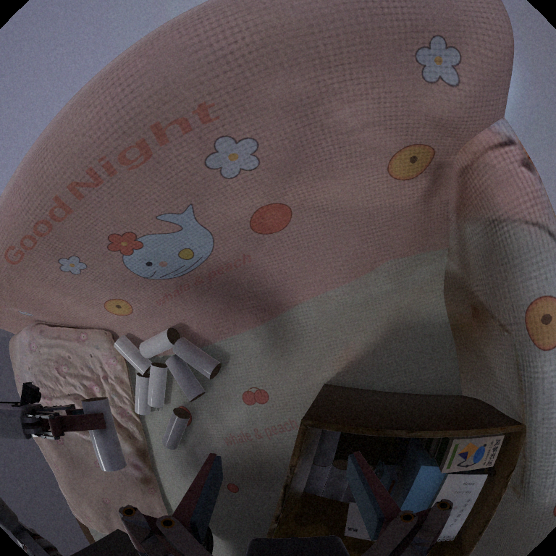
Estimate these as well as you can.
[request] how far from the white paper tube at pixel (111, 462) are the gripper tips right now
[1] 512 millimeters
[2] 266 millimeters
[reply] 2
[request] Side of the spot at pixel (354, 536) with respect to the end effector: left or right?
[1] right
[2] left
[reply] 1
[request] Which way should the end effector shift to line up with the spot at pixel (343, 391), left or right?
[1] left
[2] right
[reply] 2
[request] Is the spot at pixel (454, 401) less than 100 millimeters from where the fingers end?
[1] Yes
[2] No
[reply] 2
[request] In this wrist-cam shot, should you move up or down to point straight at the spot at pixel (354, 536)?
[1] up
[2] down
[reply] 2
[request] Along the approach vector, what's the offset from the TCP to the spot at pixel (354, 536)?
[1] 112 millimeters
[2] 180 millimeters
[reply] 1
[request] if the hand moves 380 millimeters straight ahead, does it still fall short of the spot at pixel (343, 391)
[1] Yes
[2] No
[reply] 2
